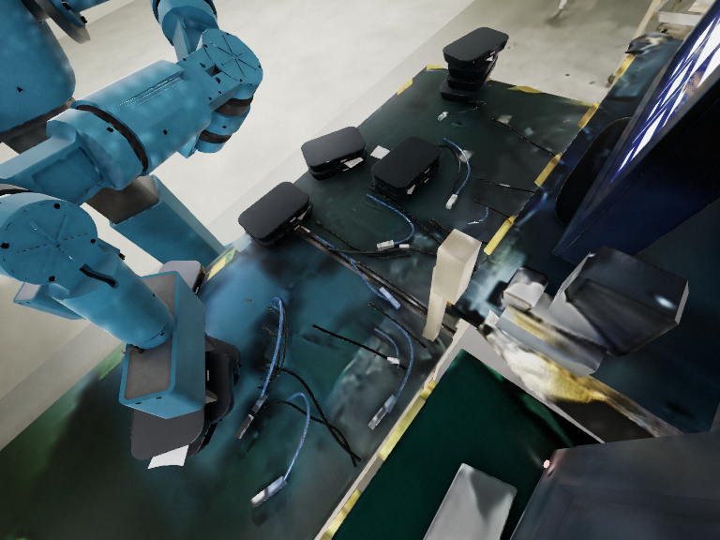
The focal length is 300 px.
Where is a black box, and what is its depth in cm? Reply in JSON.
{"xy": [415, 149], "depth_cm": 73.2}
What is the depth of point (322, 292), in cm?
64.0
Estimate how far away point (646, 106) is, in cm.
44.7
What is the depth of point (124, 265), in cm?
23.5
